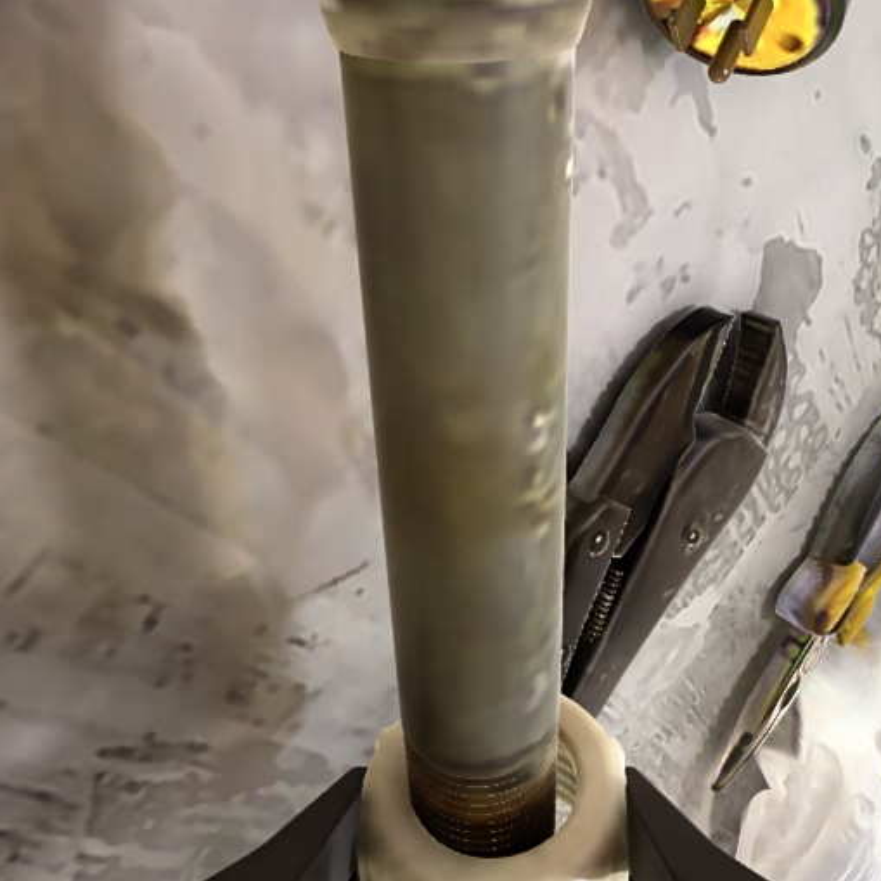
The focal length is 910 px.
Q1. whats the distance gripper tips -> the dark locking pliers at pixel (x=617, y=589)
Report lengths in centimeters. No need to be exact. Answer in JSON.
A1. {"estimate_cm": 10}

